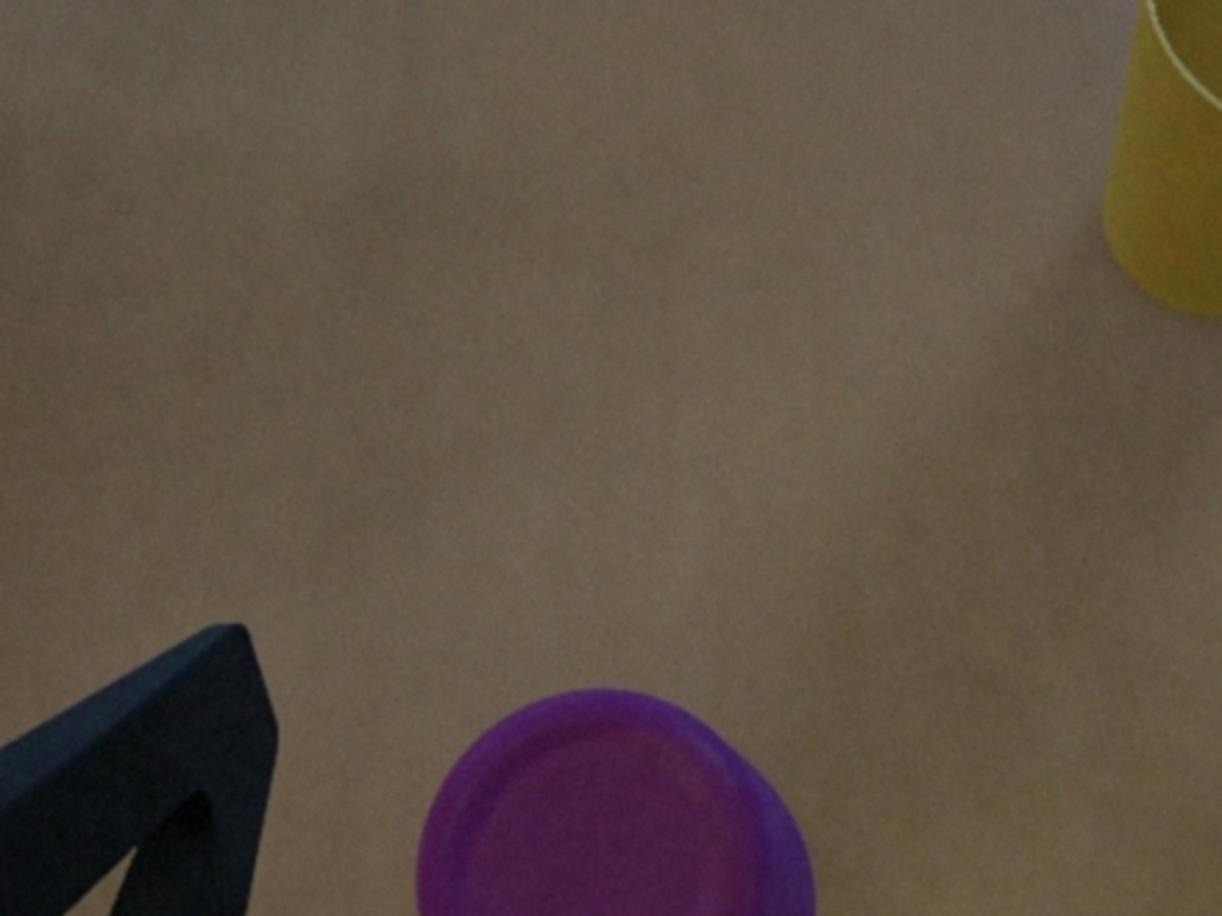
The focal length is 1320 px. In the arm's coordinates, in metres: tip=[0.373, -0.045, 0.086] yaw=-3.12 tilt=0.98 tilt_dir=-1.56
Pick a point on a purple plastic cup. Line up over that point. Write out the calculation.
Purple plastic cup: pixel (605, 903)
Going straight down, the gripper lands at: (758, 819)
Gap right in the picture ≈ -0.023 m
Gap up in the picture ≈ -0.012 m
Picture right, in the arm's axes = (cos(yaw), sin(yaw)) = (cos(-3.12), sin(-3.12)) = (-1.000, -0.022)
Picture up, in the arm's axes = (-sin(yaw), cos(yaw)) = (0.022, -1.000)
Move = gap right × picture right + gap up × picture up = -0.023 × (-1.000, -0.022) + (-0.012) × (0.022, -1.000) = (0.023, 0.013) m
Target = tip + move = (0.373, -0.045) + (0.023, 0.013) = (0.396, -0.032) m
Length of the move = √(0.023² + 0.013²) = 0.026 m
Already lined up (within 0.02 m)? 0.026 ≥ 0.02, so no
